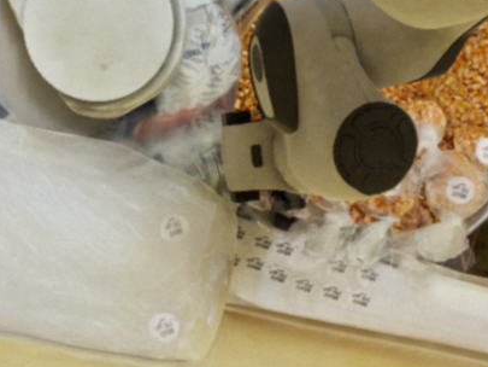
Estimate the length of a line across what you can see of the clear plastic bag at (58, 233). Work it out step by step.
Physical size ≈ 16.9 cm
Opposite edges: (32, 340), (75, 167)
Size in pixels = sqrt((75 - 32)^2 + (340 - 167)^2) = 178 px
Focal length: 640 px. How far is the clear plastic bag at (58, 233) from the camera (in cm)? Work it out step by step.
Depth = focal length * physical size / size in pixels = 640 * 16.9 / 178 = 60.8 cm
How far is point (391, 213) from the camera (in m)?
0.76
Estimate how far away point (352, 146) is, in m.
0.47
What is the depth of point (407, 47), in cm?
51.5
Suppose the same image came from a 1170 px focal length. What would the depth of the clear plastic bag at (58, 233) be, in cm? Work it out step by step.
Depth = focal length * physical size / size in pixels = 1170 * 16.9 / 178 = 111.1 cm
